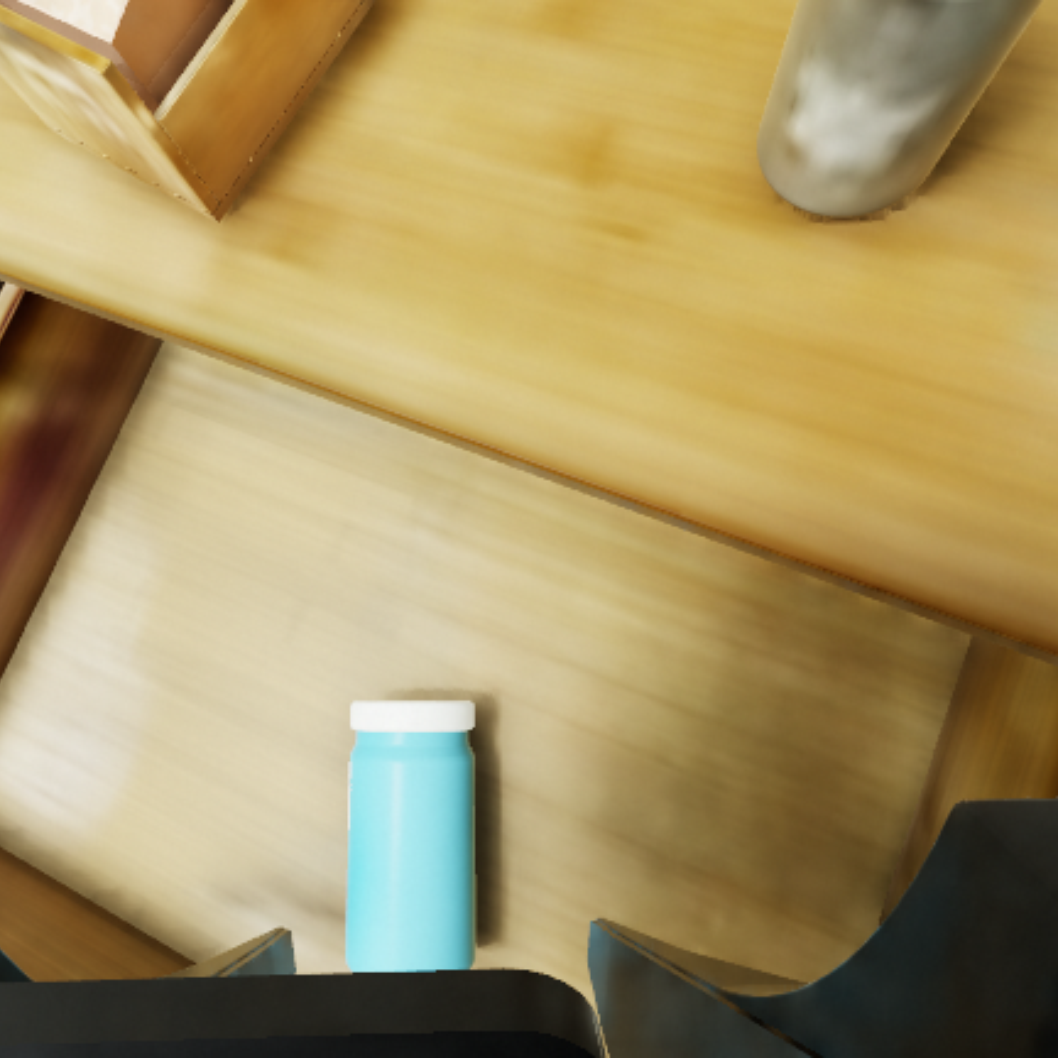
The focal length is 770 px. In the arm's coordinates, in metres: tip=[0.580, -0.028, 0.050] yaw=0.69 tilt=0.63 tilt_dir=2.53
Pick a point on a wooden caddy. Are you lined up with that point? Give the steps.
Wooden caddy: pixel (258, 91)
Spot straight below the gripper: (509, 826)
Gap right in the image ≈ -0.048 m
Gap up in the image ≈ 0.212 m
Image right, in the arm's axes = (cos(yaw), sin(yaw)) = (cos(0.69), sin(0.69)) = (0.771, 0.637)
Image up, in the arm's axes = (-sin(yaw), cos(yaw)) = (-0.637, 0.771)
Move = gap right × image right + gap up × image up = -0.048 × (0.771, 0.637) + 0.212 × (-0.637, 0.771) = (-0.172, 0.133) m
Goal = tip + move = (0.580, -0.028) + (-0.172, 0.133) = (0.408, 0.105) m
Length of the move = √((-0.172)² + 0.133²) = 0.217 m
Lined up (within 0.02 m)? 0.217 ≥ 0.02, so no
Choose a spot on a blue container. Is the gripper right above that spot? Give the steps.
Blue container: pixel (407, 777)
Spot straight below the gripper: (509, 826)
Gap right in the image ≈ -0.027 m
Gap up in the image ≈ 0.021 m
Image right, in the arm's axes = (cos(yaw), sin(yaw)) = (cos(0.69), sin(0.69)) = (0.771, 0.637)
Image up, in the arm's axes = (-sin(yaw), cos(yaw)) = (-0.637, 0.771)
Move = gap right × image right + gap up × image up = -0.027 × (0.771, 0.637) + 0.021 × (-0.637, 0.771) = (-0.034, -0.001) m
Goal = tip + move = (0.580, -0.028) + (-0.034, -0.001) = (0.546, -0.029) m
Length of the move = √((-0.034)² + (-0.001)²) = 0.034 m
Lined up (within 0.02 m)? 0.034 ≥ 0.02, so no
